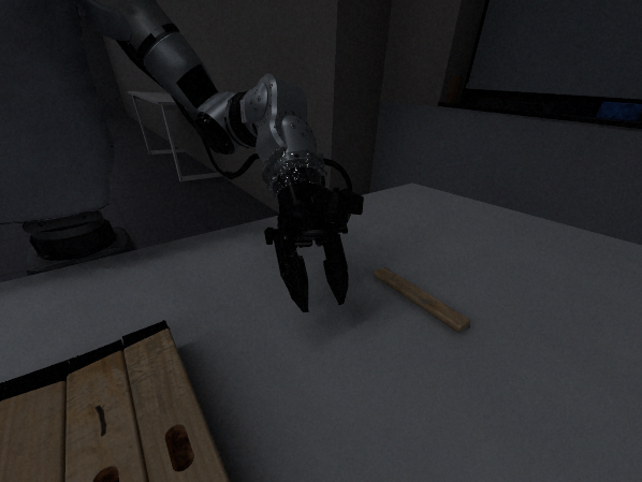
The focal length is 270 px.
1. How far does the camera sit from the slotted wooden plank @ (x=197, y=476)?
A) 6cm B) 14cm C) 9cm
B) 14cm
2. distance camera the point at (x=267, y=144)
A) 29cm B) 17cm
A) 29cm
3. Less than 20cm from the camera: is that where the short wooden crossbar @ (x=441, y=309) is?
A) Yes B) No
B) No
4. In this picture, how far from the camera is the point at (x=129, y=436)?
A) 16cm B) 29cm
A) 16cm
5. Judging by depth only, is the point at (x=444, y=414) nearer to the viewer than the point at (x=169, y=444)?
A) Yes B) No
B) No
